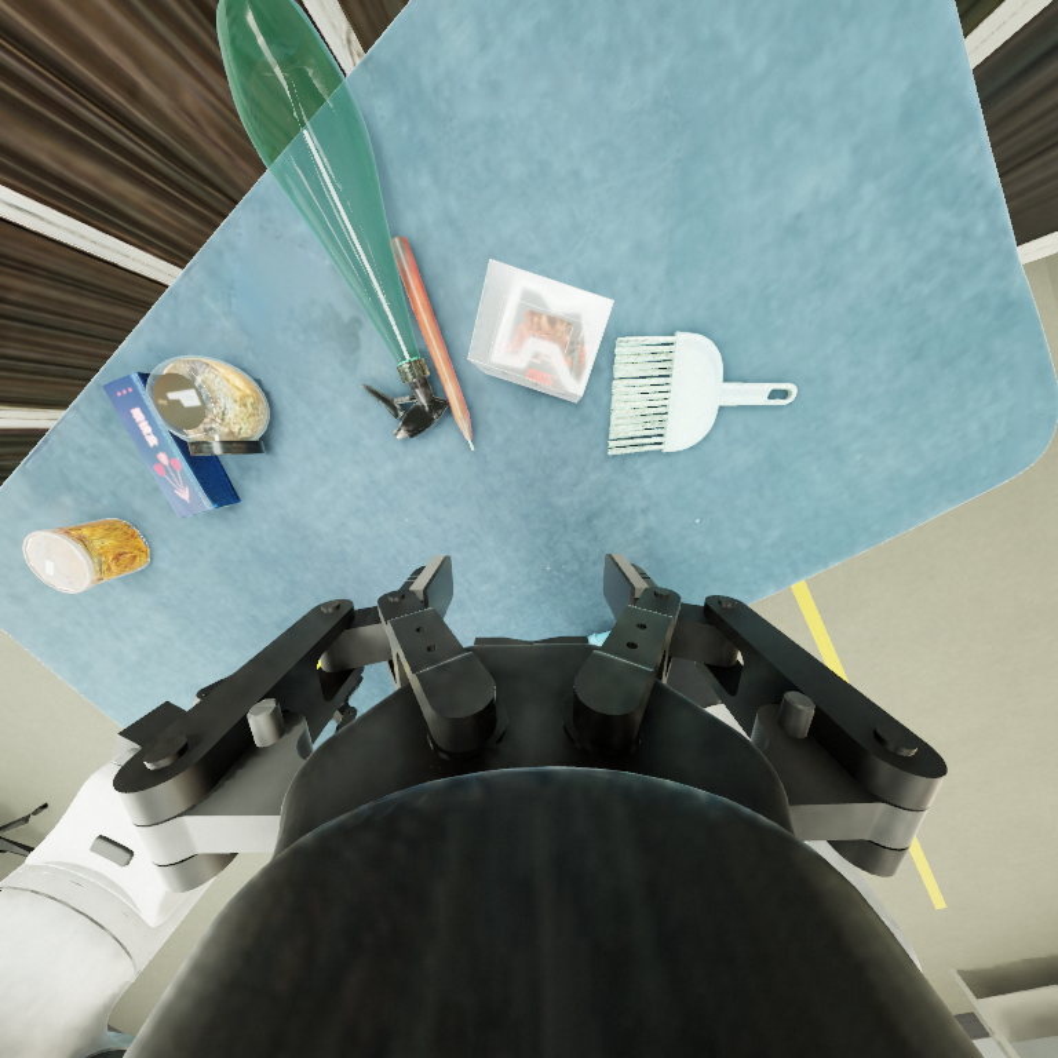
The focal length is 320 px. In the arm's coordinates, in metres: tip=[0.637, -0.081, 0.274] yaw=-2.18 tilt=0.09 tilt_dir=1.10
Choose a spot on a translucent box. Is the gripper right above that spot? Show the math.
Translucent box: pixel (517, 347)
Going straight down, the gripper lands at: (543, 484)
Error right in the picture ≈ -0.022 m
Error up in the picture ≈ 0.133 m
Picture right, in the arm's axes = (cos(yaw), sin(yaw)) = (cos(-2.18), sin(-2.18)) = (-0.572, -0.820)
Picture up, in the arm's axes = (-sin(yaw), cos(yaw)) = (0.820, -0.572)
Move = error right × picture right + error up × picture up = -0.022 × (-0.572, -0.820) + 0.133 × (0.820, -0.572) = (0.122, -0.058) m
New position = tip + move = (0.637, -0.081) + (0.122, -0.058) = (0.759, -0.139) m
Length of the move = √(0.122² + (-0.058)²) = 0.135 m
Lined up (within 0.02 m)? 0.135 ≥ 0.02, so no
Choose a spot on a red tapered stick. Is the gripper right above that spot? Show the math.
Red tapered stick: pixel (418, 288)
Going straight down, the gripper lands at: (543, 484)
Error right in the picture ≈ -0.129 m
Error up in the picture ≈ 0.203 m
Picture right, in the arm's axes = (cos(yaw), sin(yaw)) = (cos(-2.18), sin(-2.18)) = (-0.572, -0.820)
Picture up, in the arm's axes = (-sin(yaw), cos(yaw)) = (0.820, -0.572)
Move = error right × picture right + error up × picture up = -0.129 × (-0.572, -0.820) + 0.203 × (0.820, -0.572) = (0.240, -0.010) m
New position = tip + move = (0.637, -0.081) + (0.240, -0.010) = (0.877, -0.091) m
Length of the move = √(0.240² + (-0.010)²) = 0.240 m
Lined up (within 0.02 m)? 0.240 ≥ 0.02, so no
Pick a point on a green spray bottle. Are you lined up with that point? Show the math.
Green spray bottle: pixel (325, 186)
Going straight down, the gripper lands at: (543, 484)
Error right in the picture ≈ -0.177 m
Error up in the picture ≈ 0.253 m
Picture right, in the arm's axes = (cos(yaw), sin(yaw)) = (cos(-2.18), sin(-2.18)) = (-0.572, -0.820)
Picture up, in the arm's axes = (-sin(yaw), cos(yaw)) = (0.820, -0.572)
Move = error right × picture right + error up × picture up = -0.177 × (-0.572, -0.820) + 0.253 × (0.820, -0.572) = (0.309, 0.000) m
New position = tip + move = (0.637, -0.081) + (0.309, 0.000) = (0.946, -0.081) m
Length of the move = √(0.309² + 0.000²) = 0.309 m
Lined up (within 0.02 m)? 0.309 ≥ 0.02, so no
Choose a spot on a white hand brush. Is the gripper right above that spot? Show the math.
White hand brush: pixel (706, 375)
Going straight down, the gripper lands at: (543, 484)
Error right in the picture ≈ 0.170 m
Error up in the picture ≈ 0.118 m
Picture right, in the arm's axes = (cos(yaw), sin(yaw)) = (cos(-2.18), sin(-2.18)) = (-0.572, -0.820)
Picture up, in the arm's axes = (-sin(yaw), cos(yaw)) = (0.820, -0.572)
Move = error right × picture right + error up × picture up = 0.170 × (-0.572, -0.820) + 0.118 × (0.820, -0.572) = (0.000, -0.207) m
New position = tip + move = (0.637, -0.081) + (0.000, -0.207) = (0.637, -0.288) m
Length of the move = √(0.000² + (-0.207)²) = 0.207 m
Lined up (within 0.02 m)? 0.207 ≥ 0.02, so no
